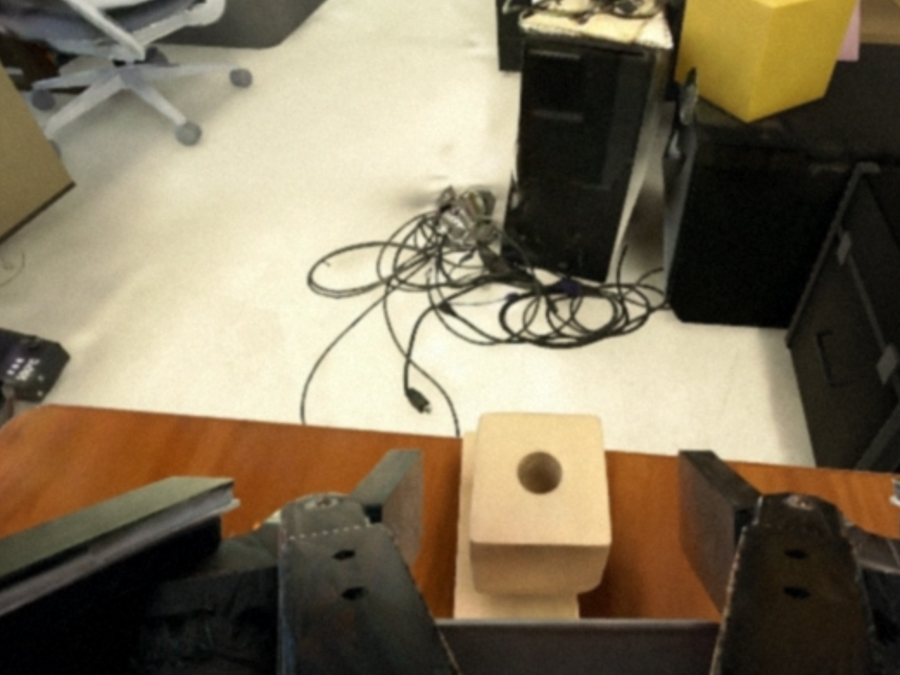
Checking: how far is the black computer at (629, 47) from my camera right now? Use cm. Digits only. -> 97.0
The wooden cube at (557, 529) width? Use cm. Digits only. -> 2.9
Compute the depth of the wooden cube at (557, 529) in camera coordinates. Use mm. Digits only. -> 122
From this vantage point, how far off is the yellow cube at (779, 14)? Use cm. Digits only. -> 89.2
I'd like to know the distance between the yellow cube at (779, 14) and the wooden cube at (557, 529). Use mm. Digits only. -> 947
